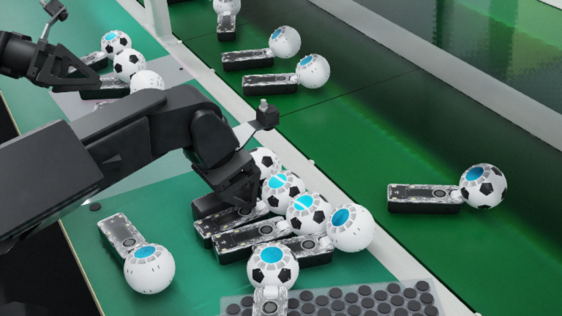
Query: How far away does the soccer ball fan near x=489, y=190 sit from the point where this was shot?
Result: 0.941 m
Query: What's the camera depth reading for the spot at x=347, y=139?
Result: 1.168 m
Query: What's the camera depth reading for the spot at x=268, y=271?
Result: 0.824 m
